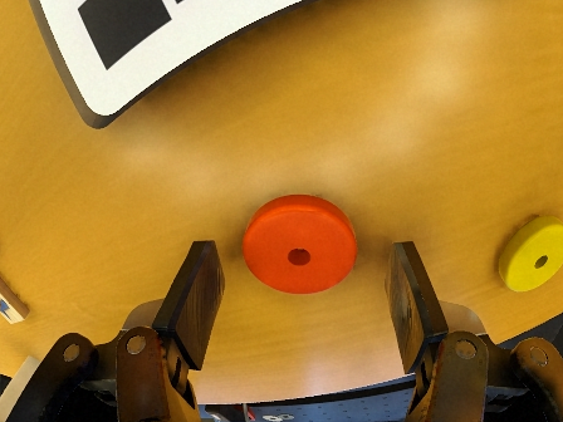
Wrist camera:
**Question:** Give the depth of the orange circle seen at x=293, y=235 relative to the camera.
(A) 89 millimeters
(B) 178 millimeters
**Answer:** (A)

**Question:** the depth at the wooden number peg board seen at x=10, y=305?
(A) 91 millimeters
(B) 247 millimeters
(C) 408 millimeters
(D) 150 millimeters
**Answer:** (D)

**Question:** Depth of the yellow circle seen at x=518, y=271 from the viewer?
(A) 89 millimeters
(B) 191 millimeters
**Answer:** (A)

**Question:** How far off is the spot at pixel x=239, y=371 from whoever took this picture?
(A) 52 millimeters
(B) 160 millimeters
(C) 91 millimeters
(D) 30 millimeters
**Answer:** (B)

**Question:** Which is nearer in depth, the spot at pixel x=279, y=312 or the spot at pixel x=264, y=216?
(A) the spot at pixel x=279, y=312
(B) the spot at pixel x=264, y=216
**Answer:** (B)

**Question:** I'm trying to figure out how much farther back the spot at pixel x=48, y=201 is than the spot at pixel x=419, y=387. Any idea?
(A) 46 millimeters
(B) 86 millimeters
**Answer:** (A)

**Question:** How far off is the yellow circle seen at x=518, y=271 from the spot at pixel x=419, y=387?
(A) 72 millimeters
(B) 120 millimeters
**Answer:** (A)

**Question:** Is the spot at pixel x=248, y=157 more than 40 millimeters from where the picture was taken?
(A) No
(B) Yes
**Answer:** (B)

